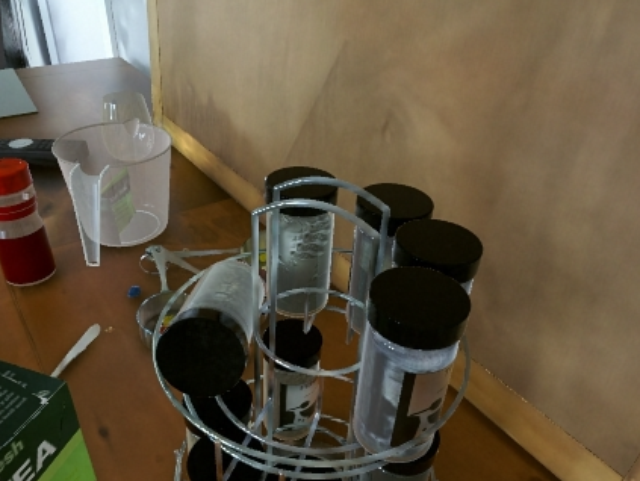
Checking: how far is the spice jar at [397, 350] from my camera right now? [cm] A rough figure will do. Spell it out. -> Twenty-three centimetres
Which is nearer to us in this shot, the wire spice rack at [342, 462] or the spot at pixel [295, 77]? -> The wire spice rack at [342, 462]
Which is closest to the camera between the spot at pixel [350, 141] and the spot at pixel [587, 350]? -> The spot at pixel [587, 350]
